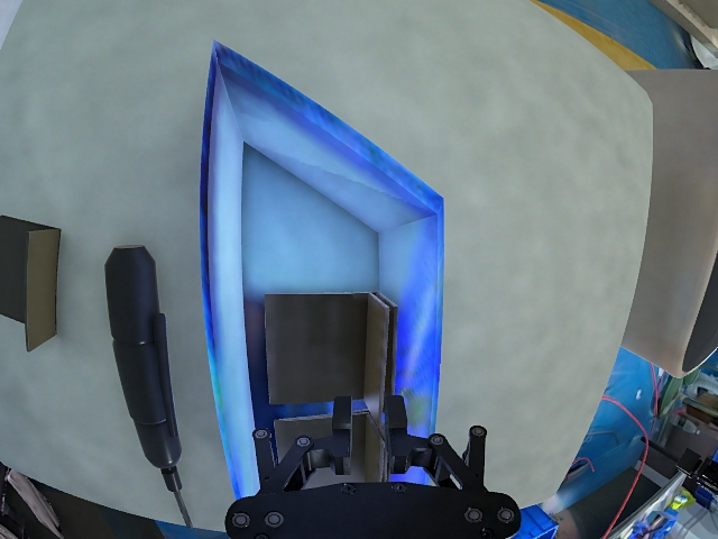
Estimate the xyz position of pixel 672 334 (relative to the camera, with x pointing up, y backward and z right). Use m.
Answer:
(-0.121, -0.443, 0.588)

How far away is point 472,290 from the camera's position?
25.2 centimetres

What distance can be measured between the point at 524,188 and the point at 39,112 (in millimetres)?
385

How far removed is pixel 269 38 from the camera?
19.0 centimetres

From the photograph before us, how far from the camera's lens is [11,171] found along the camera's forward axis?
154 mm

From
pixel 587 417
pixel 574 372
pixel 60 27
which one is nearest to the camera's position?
pixel 60 27

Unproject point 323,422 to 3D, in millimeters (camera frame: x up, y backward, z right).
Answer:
(-110, -228, -25)

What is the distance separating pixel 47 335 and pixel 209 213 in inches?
7.04

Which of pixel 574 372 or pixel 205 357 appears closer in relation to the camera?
pixel 205 357

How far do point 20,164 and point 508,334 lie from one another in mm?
416

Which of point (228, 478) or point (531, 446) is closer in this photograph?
point (228, 478)

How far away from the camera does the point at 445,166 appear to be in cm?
23.2

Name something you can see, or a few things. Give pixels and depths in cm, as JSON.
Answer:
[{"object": "bracket", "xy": [337, 347], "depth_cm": 22.5}, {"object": "black power screwdriver", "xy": [131, 355], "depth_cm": 16.9}]

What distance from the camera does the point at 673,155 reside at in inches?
15.56

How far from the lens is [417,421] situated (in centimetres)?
18.5

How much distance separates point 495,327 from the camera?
26.3 cm

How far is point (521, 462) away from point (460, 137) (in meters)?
0.333

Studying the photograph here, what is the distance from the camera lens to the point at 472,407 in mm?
272
